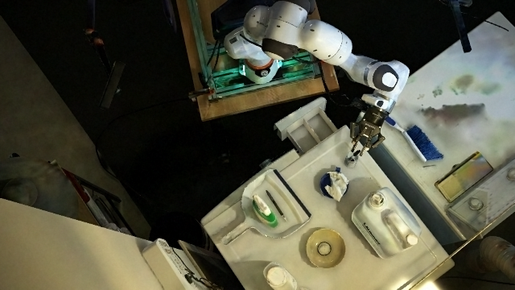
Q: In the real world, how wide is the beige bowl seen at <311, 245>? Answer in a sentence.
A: The beige bowl seen at <311, 245> is roughly 0.15 meters across.
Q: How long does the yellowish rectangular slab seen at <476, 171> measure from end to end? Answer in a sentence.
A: The longest measurement of the yellowish rectangular slab seen at <476, 171> is around 0.22 meters.
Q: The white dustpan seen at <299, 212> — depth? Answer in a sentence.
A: The white dustpan seen at <299, 212> appears at a camera distance of 2.12 meters.
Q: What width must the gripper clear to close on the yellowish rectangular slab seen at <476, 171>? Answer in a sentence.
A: The yellowish rectangular slab seen at <476, 171> measures 0.08 meters across.
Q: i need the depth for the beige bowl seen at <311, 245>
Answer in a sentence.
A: The depth of the beige bowl seen at <311, 245> is 2.08 meters.
